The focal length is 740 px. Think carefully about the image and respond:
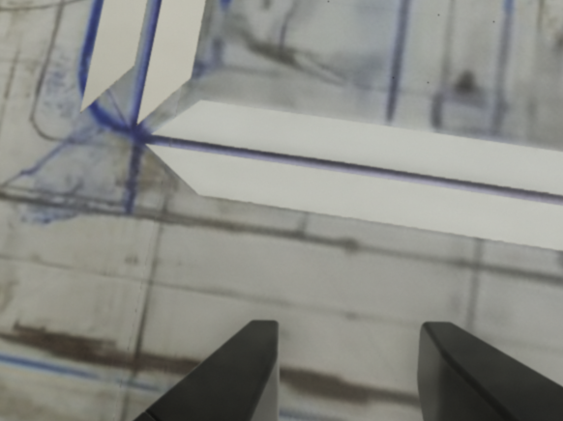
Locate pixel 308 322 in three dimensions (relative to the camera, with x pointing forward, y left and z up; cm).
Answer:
(14.8, -0.5, -2.2)

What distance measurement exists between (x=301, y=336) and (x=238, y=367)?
0.204 feet

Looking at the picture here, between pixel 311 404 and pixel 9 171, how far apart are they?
3.05 inches

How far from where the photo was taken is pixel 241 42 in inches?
6.17

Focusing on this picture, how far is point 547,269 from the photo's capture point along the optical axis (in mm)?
149

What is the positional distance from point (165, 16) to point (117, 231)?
47mm

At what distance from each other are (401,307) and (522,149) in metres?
0.040

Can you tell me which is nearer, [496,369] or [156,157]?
[496,369]

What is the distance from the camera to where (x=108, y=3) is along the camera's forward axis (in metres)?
0.157

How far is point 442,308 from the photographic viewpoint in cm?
14.8

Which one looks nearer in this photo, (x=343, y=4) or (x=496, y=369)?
(x=496, y=369)

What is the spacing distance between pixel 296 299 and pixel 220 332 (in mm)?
16

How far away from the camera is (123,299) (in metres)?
0.148

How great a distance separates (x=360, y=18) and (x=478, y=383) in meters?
0.096

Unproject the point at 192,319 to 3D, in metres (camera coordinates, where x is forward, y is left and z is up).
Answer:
(0.148, 0.018, -0.022)

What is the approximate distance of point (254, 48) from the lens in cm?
15.7

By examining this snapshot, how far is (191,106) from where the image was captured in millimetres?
154

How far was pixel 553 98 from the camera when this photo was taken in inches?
6.08

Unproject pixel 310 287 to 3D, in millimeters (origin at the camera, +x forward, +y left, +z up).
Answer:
(149, -6, -15)

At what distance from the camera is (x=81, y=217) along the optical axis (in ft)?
0.495
